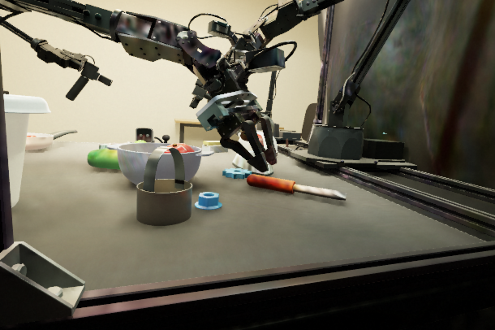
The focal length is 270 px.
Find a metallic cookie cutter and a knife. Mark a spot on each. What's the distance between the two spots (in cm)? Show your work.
Metallic cookie cutter: at (157, 209), depth ≈ 25.6 cm
Knife: at (276, 187), depth ≈ 40.7 cm
Offset across the image ≈ 12.0 cm
Depth offset = 40.7 - 25.6 = 15.1 cm
Distance = sqrt(offset across the image^2 + depth offset^2) = sqrt(12.0^2 + 15.1^2) = 19.3 cm
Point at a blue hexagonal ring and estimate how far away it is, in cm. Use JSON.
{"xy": [213, 199], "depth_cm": 31.7}
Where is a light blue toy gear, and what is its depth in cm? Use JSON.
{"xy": [243, 174], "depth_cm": 47.3}
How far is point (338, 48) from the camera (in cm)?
90.5
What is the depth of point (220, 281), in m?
0.152
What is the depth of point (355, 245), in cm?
25.3
